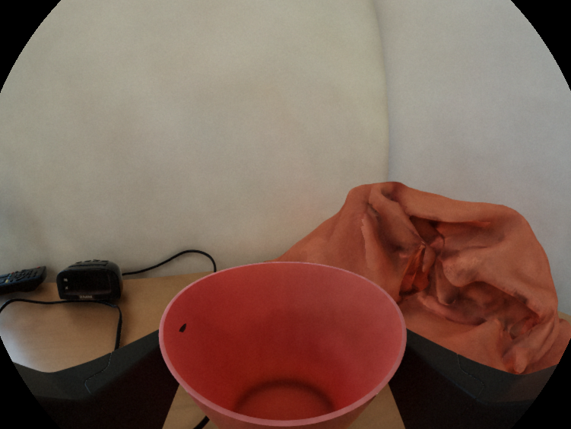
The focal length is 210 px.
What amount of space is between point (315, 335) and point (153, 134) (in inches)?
12.13

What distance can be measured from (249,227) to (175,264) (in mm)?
135

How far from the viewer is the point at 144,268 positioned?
27.6cm

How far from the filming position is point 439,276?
0.178 metres

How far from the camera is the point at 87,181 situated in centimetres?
21.2

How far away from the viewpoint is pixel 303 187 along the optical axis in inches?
14.86

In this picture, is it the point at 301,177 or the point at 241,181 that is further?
the point at 301,177

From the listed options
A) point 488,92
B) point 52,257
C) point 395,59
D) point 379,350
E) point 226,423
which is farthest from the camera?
point 395,59

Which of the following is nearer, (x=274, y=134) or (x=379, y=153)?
(x=274, y=134)

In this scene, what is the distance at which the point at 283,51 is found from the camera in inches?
12.05

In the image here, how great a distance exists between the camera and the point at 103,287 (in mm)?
177

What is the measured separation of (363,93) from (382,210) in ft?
1.173

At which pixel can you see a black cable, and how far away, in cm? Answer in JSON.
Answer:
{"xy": [117, 343], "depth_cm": 12.5}

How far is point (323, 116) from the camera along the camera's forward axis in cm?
36.9

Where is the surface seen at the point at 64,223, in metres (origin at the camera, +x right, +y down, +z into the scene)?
(-0.335, 0.013, 0.200)

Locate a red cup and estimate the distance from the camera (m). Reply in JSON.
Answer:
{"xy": [235, 341], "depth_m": 0.093}

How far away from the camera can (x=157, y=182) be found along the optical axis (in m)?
0.266

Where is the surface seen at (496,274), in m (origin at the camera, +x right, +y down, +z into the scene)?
(0.164, 0.047, 0.104)

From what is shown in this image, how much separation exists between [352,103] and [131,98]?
1.338 ft
